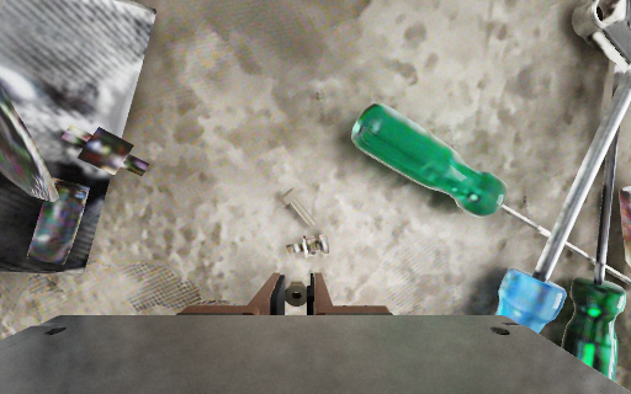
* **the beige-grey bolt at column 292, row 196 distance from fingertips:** 2 in
